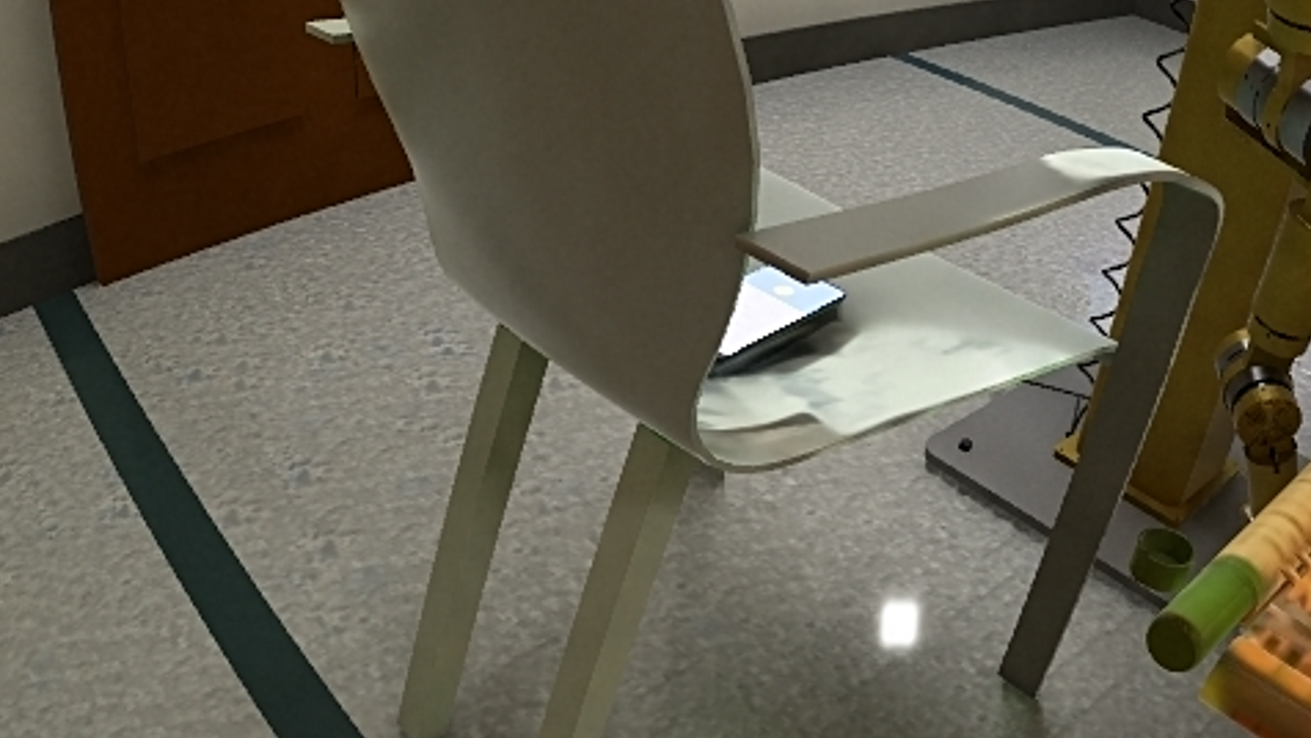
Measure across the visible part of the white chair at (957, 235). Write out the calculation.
True span ~ 54.7 cm
Opposite edges: (471, 299), (1222, 201)
Apparent span = sqrt((1222 - 471)**2 + (299 - 201)**2) = 757 px
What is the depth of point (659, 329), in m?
0.68
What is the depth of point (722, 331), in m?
0.65
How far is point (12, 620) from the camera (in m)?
1.08
